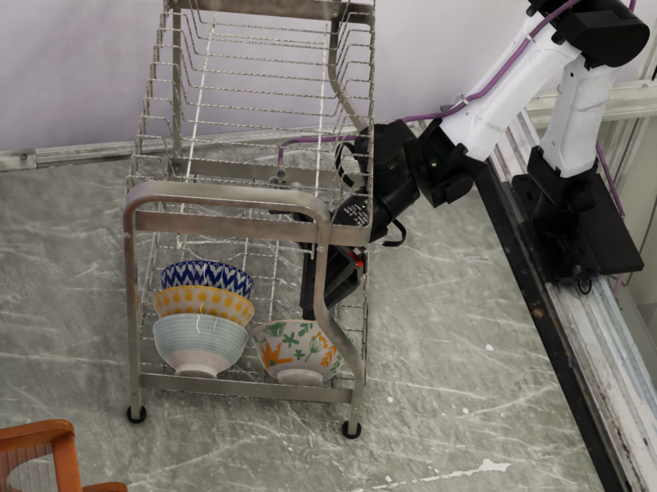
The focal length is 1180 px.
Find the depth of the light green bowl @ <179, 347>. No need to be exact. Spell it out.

four feet

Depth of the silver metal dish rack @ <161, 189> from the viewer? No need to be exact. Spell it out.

four feet

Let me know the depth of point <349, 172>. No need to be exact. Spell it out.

four feet

